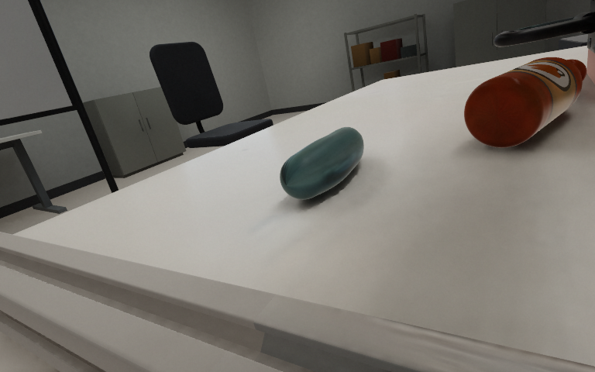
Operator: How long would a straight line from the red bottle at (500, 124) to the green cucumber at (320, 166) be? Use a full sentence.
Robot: The distance separating the red bottle at (500, 124) and the green cucumber at (320, 166) is roughly 88 mm.
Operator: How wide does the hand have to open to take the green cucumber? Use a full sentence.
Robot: Side to side, the width of the green cucumber is about 21 mm.
